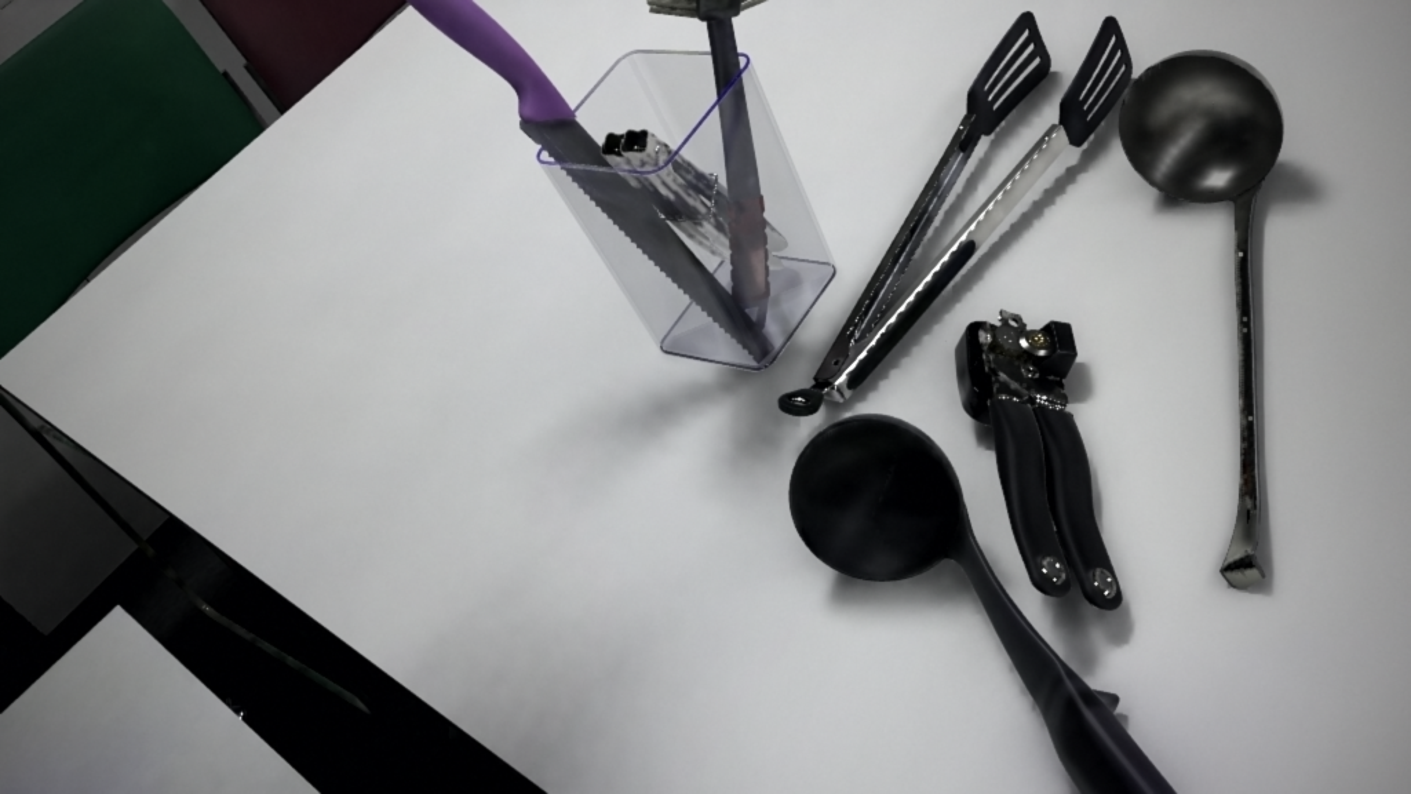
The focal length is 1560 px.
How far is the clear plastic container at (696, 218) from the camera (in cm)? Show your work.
Real size ≈ 20.0 cm
Edges: (613, 63), (790, 338)
Apparent size = √((790 − 613)² + (338 − 63)²) = 327 px
Depth = focal length × real size ÷ apparent size = 1560 × 20.0 ÷ 327 = 95.4 cm
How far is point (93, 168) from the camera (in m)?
1.944
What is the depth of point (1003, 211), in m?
0.943
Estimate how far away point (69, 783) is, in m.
0.928
